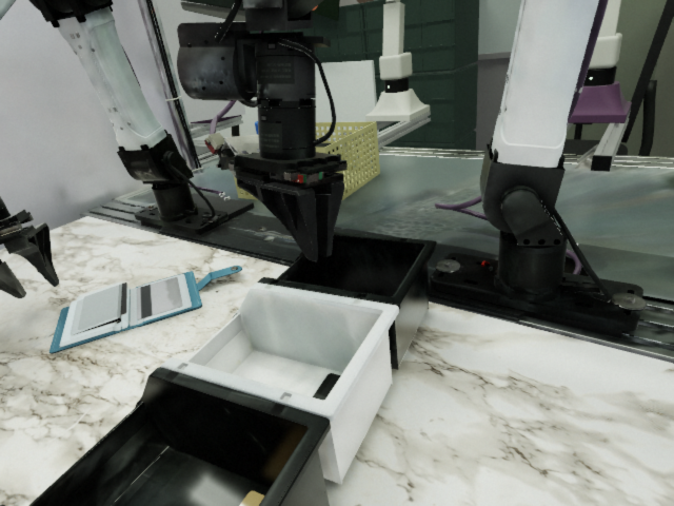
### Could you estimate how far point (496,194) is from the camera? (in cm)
40.1 centimeters.

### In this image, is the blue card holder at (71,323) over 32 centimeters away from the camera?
Yes

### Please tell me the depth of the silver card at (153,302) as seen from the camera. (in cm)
Approximately 55.1 centimeters.

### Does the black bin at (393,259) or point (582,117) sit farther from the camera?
The farther one is point (582,117).

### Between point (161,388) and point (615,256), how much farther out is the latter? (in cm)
About 21.3 centimeters further away.

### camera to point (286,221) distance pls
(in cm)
The depth is 45.8 centimeters.

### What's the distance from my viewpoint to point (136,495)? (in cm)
It's about 31.2 centimeters away.

